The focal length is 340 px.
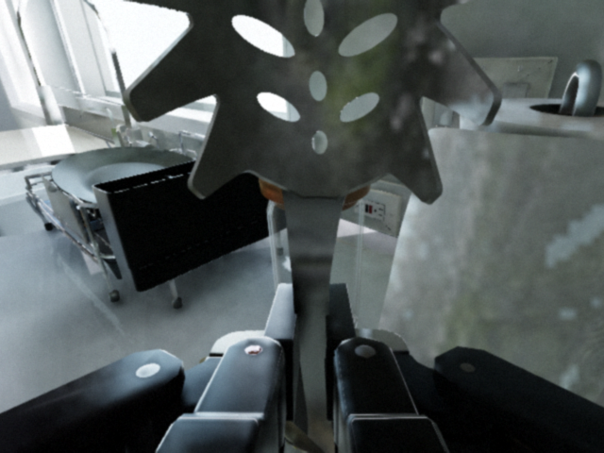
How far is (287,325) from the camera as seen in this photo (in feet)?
0.272

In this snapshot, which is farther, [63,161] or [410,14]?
[63,161]

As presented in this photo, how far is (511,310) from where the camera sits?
0.522 ft

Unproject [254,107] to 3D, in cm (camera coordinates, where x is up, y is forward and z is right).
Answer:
(2.9, 8.2, -1.1)

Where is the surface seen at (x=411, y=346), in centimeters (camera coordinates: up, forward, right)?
(-7.5, 21.0, 6.9)

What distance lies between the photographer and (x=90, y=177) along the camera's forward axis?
1.900 ft

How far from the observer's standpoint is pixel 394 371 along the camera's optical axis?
0.060 m

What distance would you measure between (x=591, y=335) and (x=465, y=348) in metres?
0.146

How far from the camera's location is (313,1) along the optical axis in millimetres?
617

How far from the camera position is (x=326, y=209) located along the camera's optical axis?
8.2cm

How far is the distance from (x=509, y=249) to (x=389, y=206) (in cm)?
48.9

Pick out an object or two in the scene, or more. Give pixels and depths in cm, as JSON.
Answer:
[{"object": "steel roll holder", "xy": [588, 72], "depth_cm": 14.8}, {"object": "dish rack", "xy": [73, 224], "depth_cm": 53.0}, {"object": "steel pasta server", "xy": [361, 143], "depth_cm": 8.2}]

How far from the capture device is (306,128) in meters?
0.086

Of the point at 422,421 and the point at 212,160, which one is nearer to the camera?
the point at 422,421

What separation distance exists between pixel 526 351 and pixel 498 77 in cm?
41.3

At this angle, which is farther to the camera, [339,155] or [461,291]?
[461,291]

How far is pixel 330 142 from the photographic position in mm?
85

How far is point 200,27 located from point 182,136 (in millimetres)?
1131
